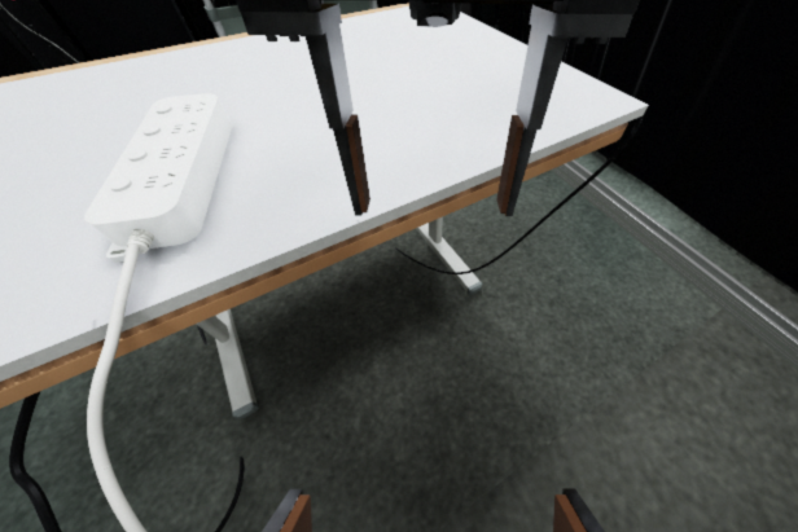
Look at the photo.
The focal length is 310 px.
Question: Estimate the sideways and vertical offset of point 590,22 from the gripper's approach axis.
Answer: right 5.4 centimeters, up 15.9 centimeters

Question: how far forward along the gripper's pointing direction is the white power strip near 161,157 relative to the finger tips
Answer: 20.2 centimeters

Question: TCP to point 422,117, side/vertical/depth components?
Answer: left 1.0 centimeters, up 25.0 centimeters, forward 31.1 centimeters

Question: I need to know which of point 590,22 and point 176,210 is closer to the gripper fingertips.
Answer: point 590,22

